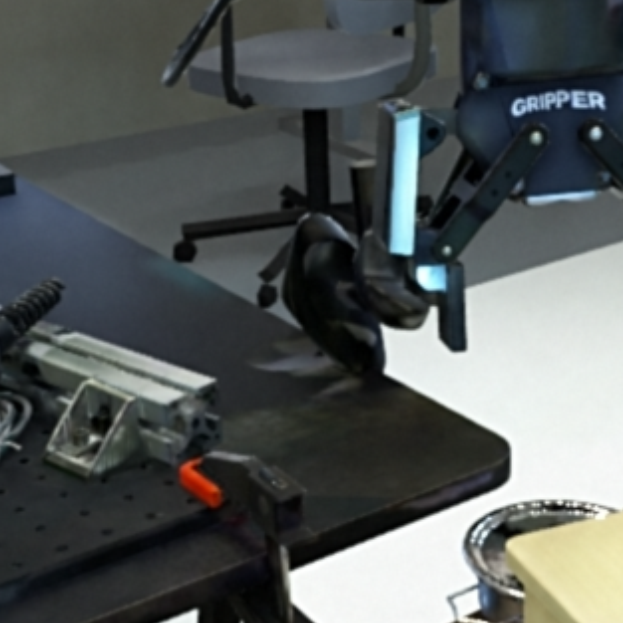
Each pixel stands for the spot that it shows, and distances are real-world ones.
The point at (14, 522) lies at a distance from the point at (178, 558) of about 0.090 m.
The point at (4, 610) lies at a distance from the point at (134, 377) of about 0.172 m.
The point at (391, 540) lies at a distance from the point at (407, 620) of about 0.215 m.
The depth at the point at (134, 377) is 0.874 m.
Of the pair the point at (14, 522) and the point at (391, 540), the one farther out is the point at (391, 540).
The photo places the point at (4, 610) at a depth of 0.749 m.
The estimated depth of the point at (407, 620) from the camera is 2.039 m.
